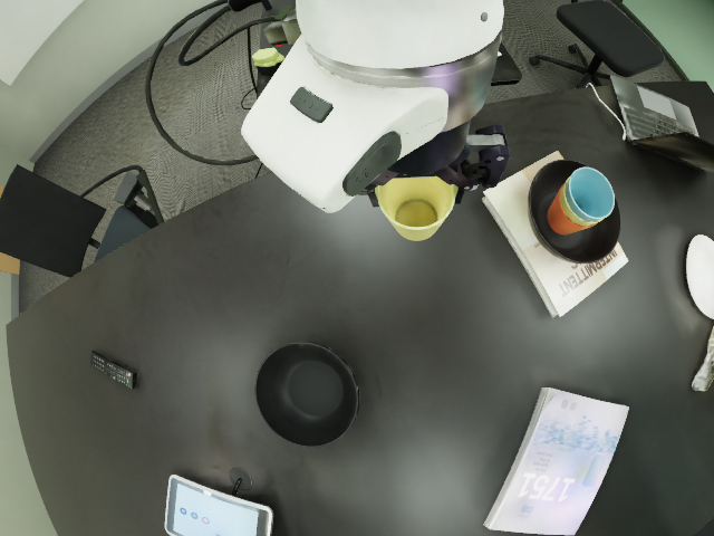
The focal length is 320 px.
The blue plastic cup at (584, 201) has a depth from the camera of 0.403 metres.
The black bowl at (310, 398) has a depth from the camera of 0.513 metres.
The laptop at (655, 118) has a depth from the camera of 0.473 metres.
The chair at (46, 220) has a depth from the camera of 0.870 metres.
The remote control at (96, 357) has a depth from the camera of 0.629 metres.
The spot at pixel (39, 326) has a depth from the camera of 0.740 metres.
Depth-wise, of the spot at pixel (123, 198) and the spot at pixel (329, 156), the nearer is the spot at pixel (329, 156).
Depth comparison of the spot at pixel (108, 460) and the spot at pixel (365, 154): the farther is the spot at pixel (108, 460).
